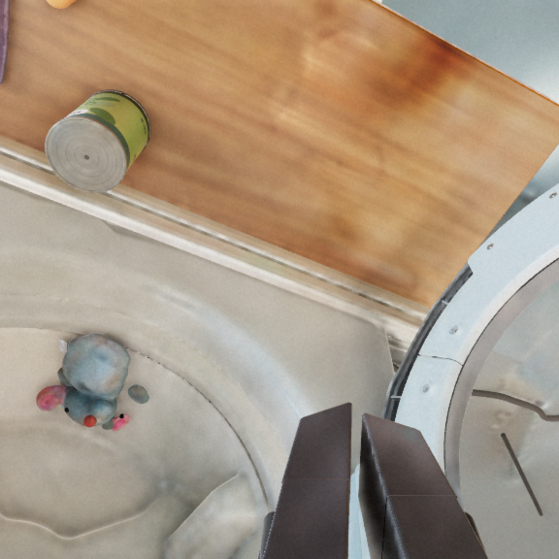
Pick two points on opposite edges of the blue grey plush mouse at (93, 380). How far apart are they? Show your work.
Real size ≈ 5.5 cm
Edge pixels: (77, 423), (109, 338)
Size in the image = √((109 − 77)² + (423 − 338)²) = 91 px
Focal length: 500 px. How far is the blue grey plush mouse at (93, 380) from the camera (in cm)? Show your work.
Depth = focal length × real size ÷ size in the image = 500 × 5.5 ÷ 91 = 30.2 cm
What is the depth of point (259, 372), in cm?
29.0
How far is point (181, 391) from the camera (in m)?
0.305
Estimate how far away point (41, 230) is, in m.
0.285
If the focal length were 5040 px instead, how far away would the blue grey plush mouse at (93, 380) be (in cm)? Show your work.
Depth = focal length × real size ÷ size in the image = 5040 × 5.5 ÷ 91 = 304.6 cm
